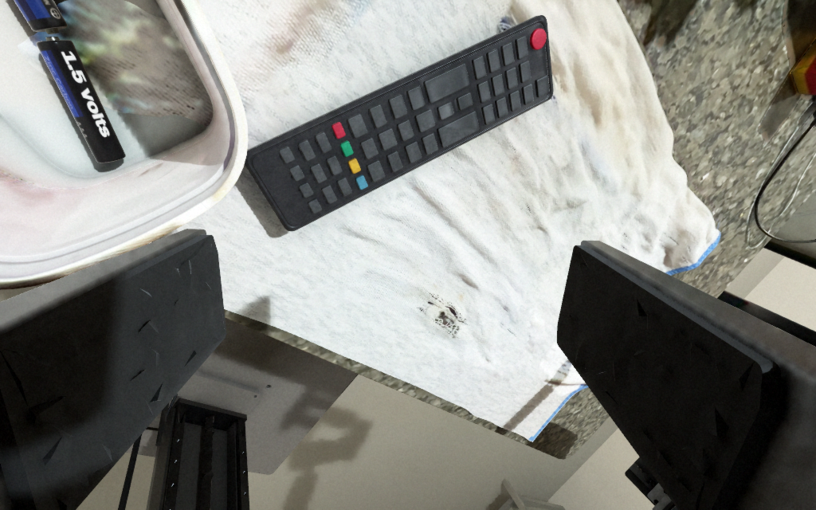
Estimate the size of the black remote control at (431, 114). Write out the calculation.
Physical span: about 16.7 cm
Opposite edges: (263, 193), (550, 60)
Span in pixels = sqrt((550 - 263)^2 + (193 - 60)^2) = 316 px
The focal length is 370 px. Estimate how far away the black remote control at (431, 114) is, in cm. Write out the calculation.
Depth = focal length * physical span / span in pixels = 370 * 16.7 / 316 = 19.6 cm
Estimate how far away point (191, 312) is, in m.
0.07
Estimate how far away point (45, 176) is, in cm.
14.4
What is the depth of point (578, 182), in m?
0.28
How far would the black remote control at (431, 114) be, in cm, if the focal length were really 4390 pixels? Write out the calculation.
Depth = focal length * physical span / span in pixels = 4390 * 16.7 / 316 = 232.0 cm
